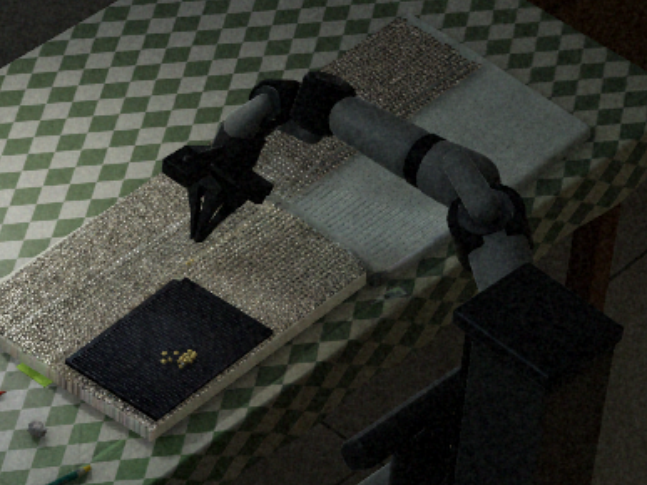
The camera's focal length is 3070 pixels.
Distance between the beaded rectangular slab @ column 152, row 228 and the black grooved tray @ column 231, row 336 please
0.21 m
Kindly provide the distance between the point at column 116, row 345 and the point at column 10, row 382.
0.13 m
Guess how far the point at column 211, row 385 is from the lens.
3.51 m
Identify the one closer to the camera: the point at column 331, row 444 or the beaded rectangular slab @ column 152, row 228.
The beaded rectangular slab @ column 152, row 228
